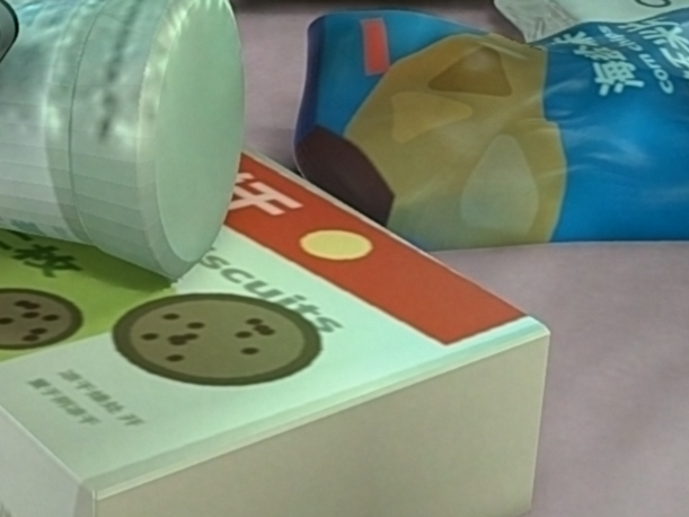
estimated depth of the surface at (399, 125)	17 inches.
the small white jar @ (93, 94) depth estimate	12 inches.
the surface at (550, 200) to the small white jar @ (93, 94) straight line	7 inches.
more distant: the surface at (550, 200) or the surface at (1, 250)	The surface at (550, 200).
the blue snack bag @ (444, 89) depth from viewpoint	18 inches.
camera depth of the surface at (114, 149)	12 inches.
the surface at (390, 269) camera range	13 inches.
depth of the surface at (522, 444)	13 inches.
